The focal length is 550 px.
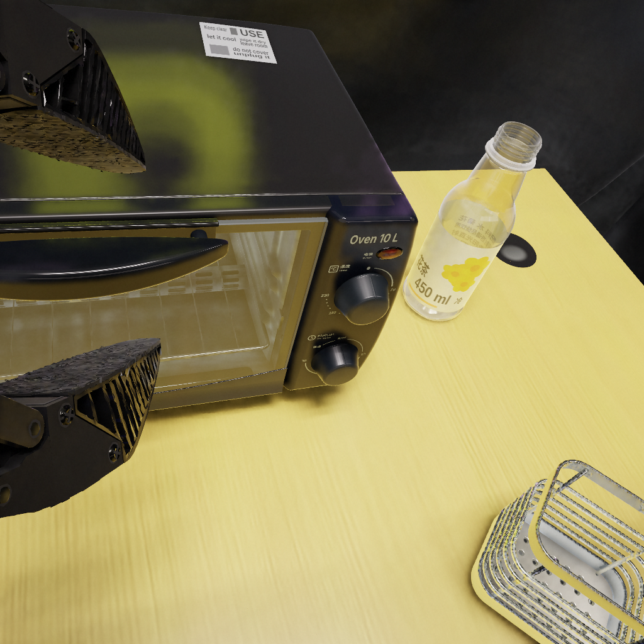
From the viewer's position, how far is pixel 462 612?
38.3 centimetres

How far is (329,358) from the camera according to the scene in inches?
15.63

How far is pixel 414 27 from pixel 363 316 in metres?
0.545

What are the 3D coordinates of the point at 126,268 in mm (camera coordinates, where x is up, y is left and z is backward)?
(24, 88, -250)

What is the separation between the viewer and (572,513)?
15.32 inches

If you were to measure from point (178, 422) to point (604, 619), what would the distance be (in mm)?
339

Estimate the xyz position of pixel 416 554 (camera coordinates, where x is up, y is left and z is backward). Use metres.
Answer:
(-0.169, -0.068, -0.402)

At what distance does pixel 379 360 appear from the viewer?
507 mm

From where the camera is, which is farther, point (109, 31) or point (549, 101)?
point (549, 101)

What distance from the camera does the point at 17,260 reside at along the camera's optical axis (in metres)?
0.238

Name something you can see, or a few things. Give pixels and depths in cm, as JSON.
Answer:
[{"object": "silver wire utensil basket", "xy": [586, 592], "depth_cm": 30.9}, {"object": "clear container", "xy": [460, 257], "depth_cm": 48.1}]

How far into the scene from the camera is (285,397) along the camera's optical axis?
46.1 cm

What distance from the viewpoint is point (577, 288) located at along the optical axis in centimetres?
63.3

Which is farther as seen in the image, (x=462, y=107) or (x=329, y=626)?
(x=462, y=107)

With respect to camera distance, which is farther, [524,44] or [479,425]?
[524,44]

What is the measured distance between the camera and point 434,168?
925 millimetres

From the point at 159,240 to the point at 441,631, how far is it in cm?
31.3

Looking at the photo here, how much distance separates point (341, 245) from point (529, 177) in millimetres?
548
